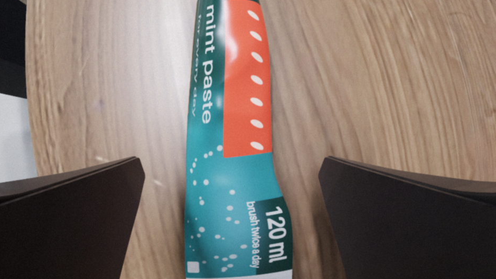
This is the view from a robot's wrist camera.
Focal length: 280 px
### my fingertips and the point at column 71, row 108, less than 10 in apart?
yes

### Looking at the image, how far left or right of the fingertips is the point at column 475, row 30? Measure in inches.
right: 8.0

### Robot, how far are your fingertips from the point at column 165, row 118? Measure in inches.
2.5

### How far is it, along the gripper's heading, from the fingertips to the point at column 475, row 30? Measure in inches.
3.8

